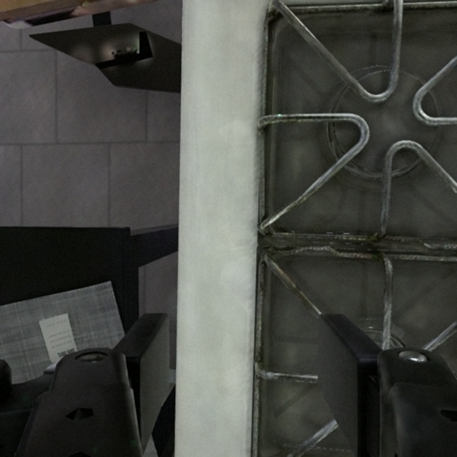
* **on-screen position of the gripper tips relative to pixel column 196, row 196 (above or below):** Below.
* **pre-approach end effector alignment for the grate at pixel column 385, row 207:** Right by 125 mm, up by 41 mm.
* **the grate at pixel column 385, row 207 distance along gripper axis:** 228 mm.
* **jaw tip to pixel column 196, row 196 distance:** 284 mm.
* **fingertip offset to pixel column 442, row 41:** Right by 192 mm, up by 193 mm, forward by 275 mm.
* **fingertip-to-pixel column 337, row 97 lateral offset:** Right by 97 mm.
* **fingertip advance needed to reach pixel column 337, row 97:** 279 mm.
